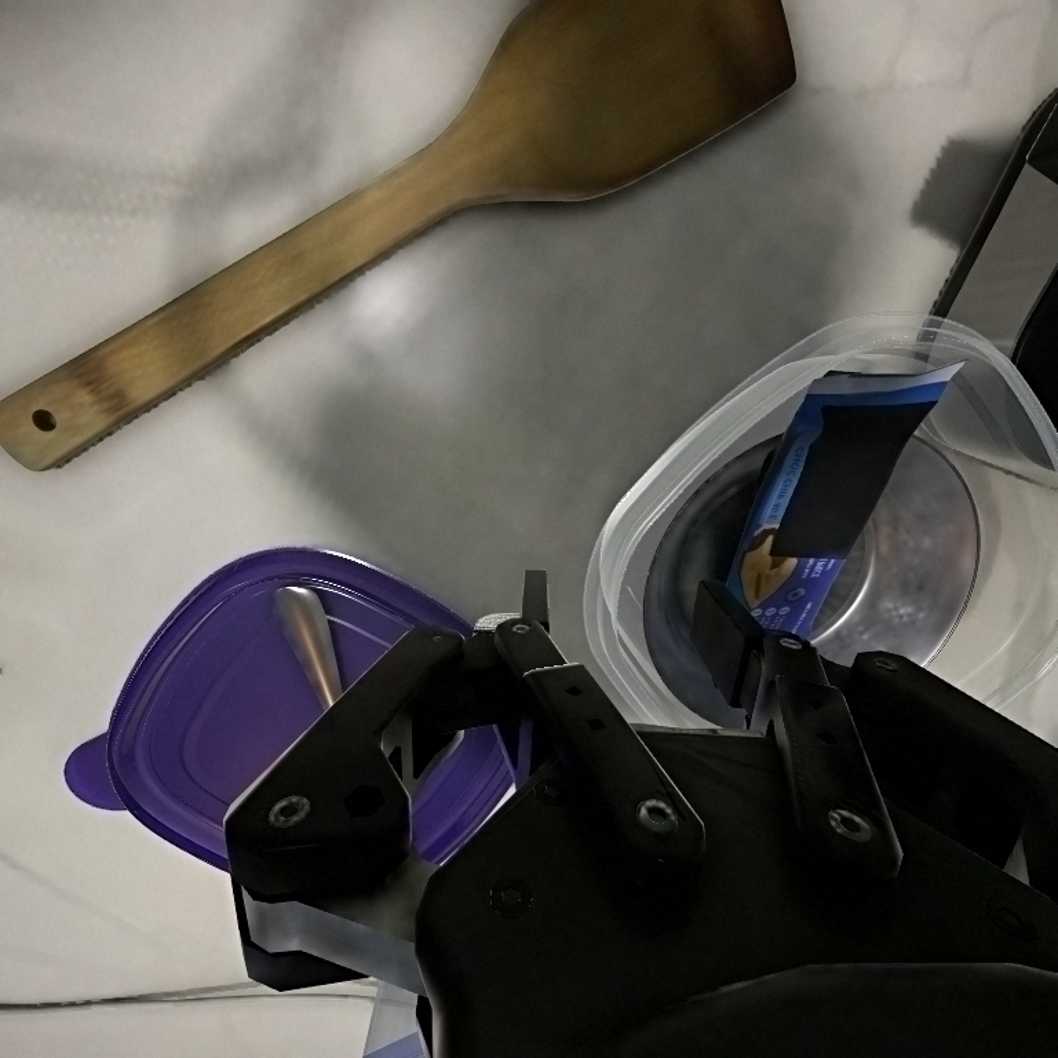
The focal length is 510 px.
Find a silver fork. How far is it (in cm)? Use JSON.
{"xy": [303, 606], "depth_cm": 20.5}
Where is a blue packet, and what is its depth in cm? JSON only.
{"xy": [806, 495], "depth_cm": 17.4}
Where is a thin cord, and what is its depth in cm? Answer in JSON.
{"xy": [14, 1013], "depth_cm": 26.6}
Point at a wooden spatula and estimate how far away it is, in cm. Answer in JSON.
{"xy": [577, 88], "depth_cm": 16.2}
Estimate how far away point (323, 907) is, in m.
0.064
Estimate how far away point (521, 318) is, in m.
0.187
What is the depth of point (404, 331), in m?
0.185
